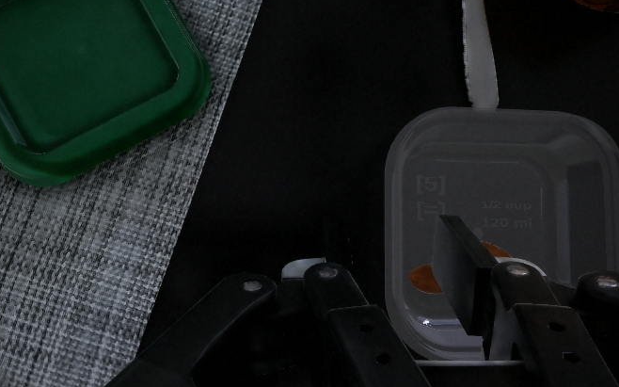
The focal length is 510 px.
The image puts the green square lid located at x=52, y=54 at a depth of 19.8 cm.
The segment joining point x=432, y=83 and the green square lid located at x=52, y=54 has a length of 15.7 cm.
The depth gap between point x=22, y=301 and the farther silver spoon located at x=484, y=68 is 3.1 cm.
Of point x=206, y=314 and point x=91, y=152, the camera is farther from point x=91, y=152.
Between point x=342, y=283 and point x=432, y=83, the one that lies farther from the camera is point x=432, y=83.
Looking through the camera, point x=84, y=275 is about 19.5 cm away.
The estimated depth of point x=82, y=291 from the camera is 19.4 cm.
